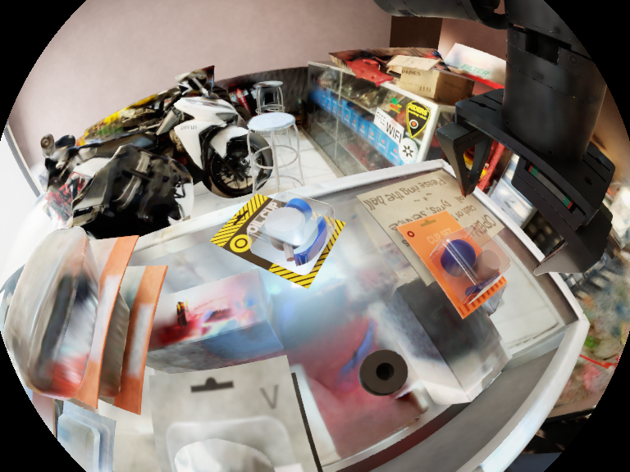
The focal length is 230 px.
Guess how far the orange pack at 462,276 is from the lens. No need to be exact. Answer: 7 inches
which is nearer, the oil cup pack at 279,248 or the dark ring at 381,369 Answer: The dark ring
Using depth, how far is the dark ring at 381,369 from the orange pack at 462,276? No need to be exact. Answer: 4 inches
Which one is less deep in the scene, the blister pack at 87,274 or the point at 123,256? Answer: The blister pack at 87,274
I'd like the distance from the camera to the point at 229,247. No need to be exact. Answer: 9 inches
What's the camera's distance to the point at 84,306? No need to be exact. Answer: 3 inches
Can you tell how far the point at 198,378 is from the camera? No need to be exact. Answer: 4 inches
